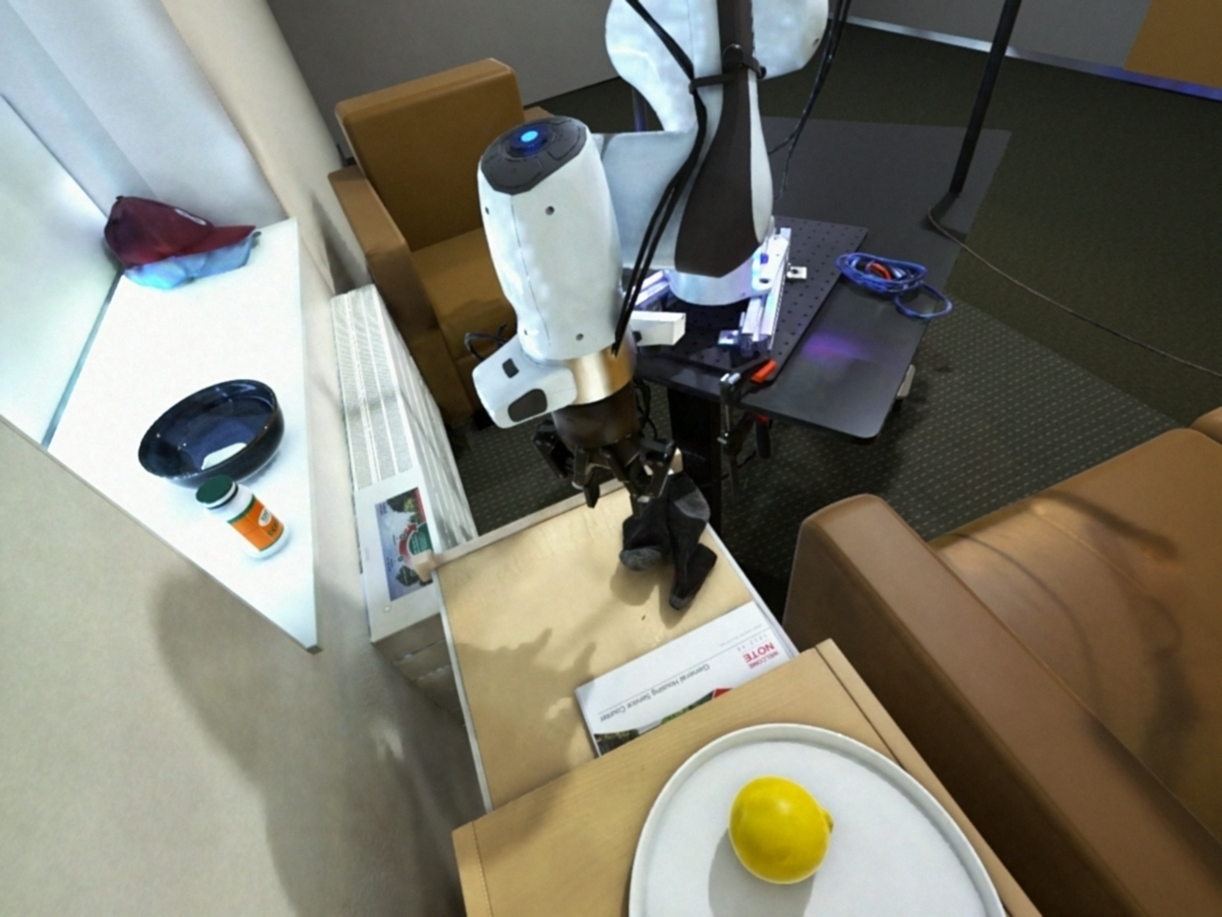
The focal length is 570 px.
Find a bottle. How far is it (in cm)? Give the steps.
Pixel: (217, 500)
Edge pixels: (206, 481), (276, 551)
Size in the image = √((276 − 206)² + (551 − 481)²) = 99 px
Physical size ≈ 11.1 cm
Depth = focal length × physical size / size in the image = 570 × 11.1 / 99 = 63.9 cm
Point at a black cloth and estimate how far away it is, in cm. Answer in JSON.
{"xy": [664, 515], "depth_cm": 67.9}
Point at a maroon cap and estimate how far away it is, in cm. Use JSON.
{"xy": [136, 232], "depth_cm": 117.0}
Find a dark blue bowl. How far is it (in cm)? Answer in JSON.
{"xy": [190, 440], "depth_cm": 83.0}
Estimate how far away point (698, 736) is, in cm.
52.3
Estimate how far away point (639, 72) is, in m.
0.684
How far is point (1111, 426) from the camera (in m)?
1.575
